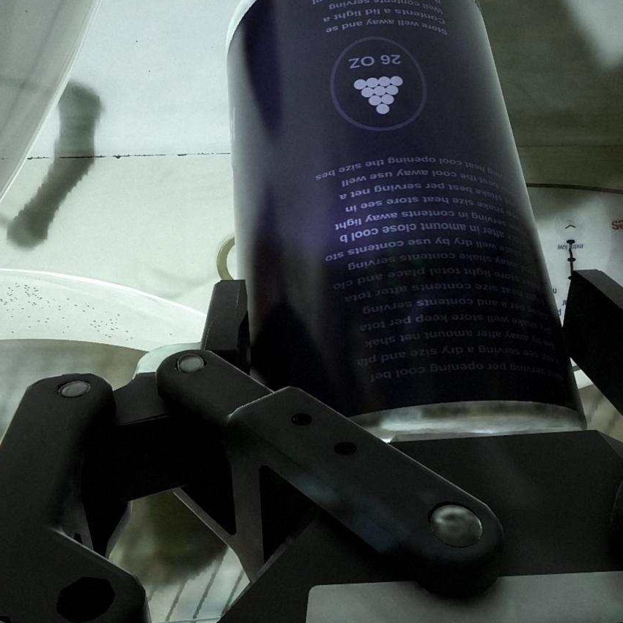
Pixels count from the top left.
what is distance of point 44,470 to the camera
9.1 cm.

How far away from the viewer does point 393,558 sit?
7.6 cm.

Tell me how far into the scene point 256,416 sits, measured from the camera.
9.4 cm.

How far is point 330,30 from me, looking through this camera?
17.5 cm.

